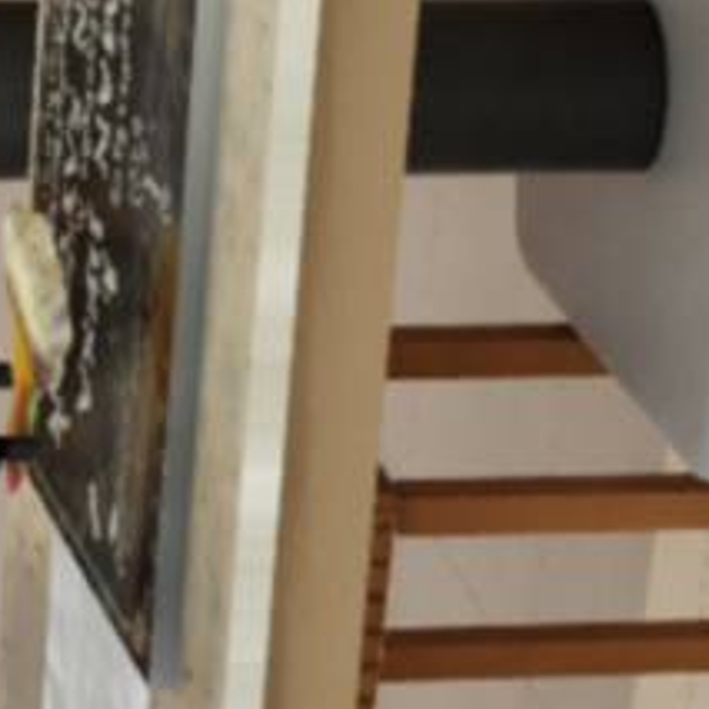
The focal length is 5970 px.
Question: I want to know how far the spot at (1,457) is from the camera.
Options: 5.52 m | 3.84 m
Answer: 3.84 m

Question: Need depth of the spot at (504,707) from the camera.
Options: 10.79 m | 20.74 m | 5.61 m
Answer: 5.61 m

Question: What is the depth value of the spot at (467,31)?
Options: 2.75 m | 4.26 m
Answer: 4.26 m

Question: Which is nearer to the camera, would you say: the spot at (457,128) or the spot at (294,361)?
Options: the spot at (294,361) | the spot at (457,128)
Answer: the spot at (294,361)

